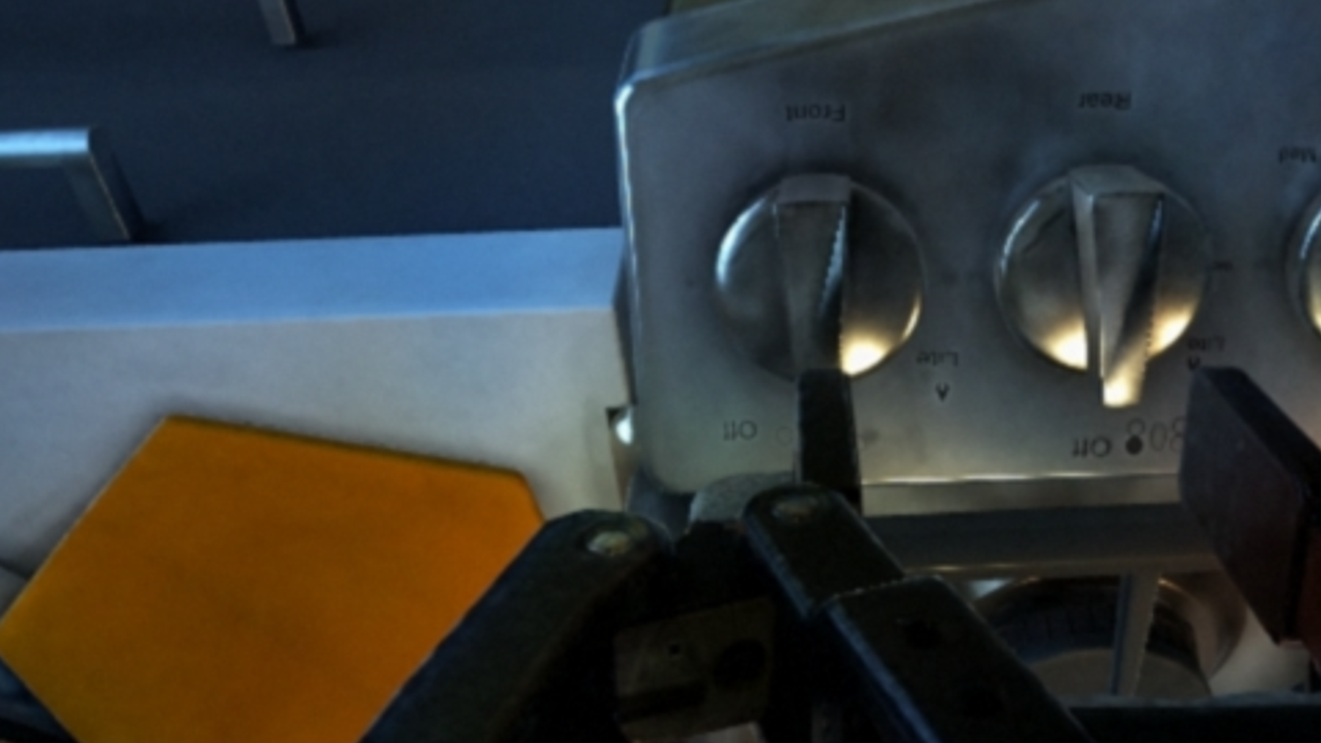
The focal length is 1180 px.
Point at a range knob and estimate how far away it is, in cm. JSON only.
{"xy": [821, 265], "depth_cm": 25.8}
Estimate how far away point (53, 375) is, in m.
0.330
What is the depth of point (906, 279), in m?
0.278
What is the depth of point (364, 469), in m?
0.347
